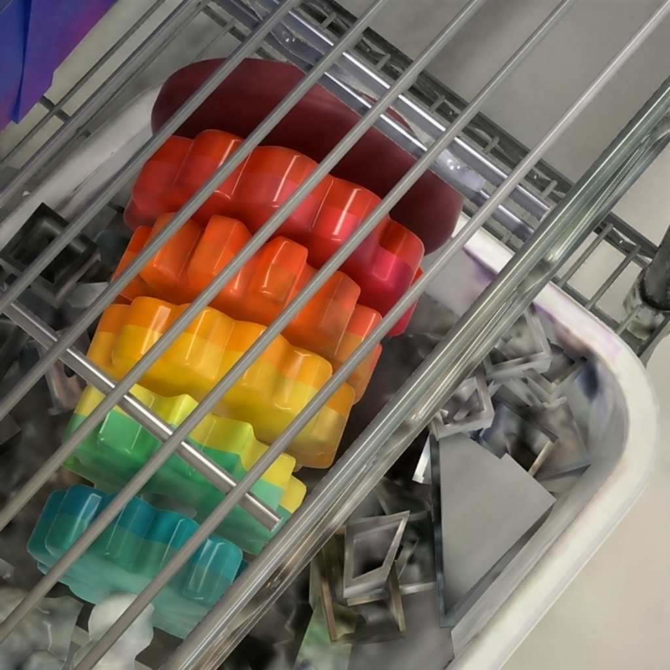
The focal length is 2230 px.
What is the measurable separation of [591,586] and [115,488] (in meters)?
0.40

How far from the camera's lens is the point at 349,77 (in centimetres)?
63.5

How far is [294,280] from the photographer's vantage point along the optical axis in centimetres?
97.1

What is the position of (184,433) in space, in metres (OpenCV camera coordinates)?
(-0.039, 0.026, 0.582)

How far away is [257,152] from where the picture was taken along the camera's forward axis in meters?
0.99

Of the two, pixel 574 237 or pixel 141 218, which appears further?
pixel 141 218

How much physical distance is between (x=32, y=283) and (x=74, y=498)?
15.4 cm

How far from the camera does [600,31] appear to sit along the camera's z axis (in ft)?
4.69

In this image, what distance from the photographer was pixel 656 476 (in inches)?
52.52

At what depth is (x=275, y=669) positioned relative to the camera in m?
1.05

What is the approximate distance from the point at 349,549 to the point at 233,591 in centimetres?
45.2

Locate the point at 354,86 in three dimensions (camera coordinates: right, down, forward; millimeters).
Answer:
(6, -71, 635)

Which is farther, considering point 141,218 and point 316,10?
point 316,10

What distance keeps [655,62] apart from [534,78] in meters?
0.08

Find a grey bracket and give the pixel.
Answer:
[371, 568]

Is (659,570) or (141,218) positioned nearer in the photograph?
(141,218)

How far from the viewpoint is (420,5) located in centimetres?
143.0

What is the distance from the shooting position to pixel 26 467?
106.6 cm
